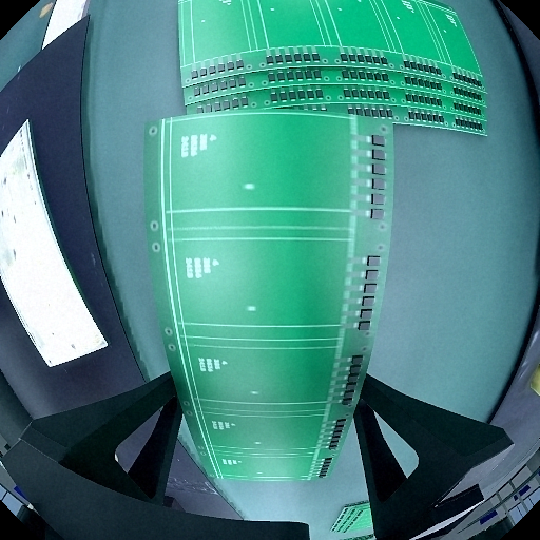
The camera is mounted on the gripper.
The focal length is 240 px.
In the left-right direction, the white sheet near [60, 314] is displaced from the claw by 16 cm left.
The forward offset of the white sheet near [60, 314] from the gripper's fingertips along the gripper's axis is 3 cm.
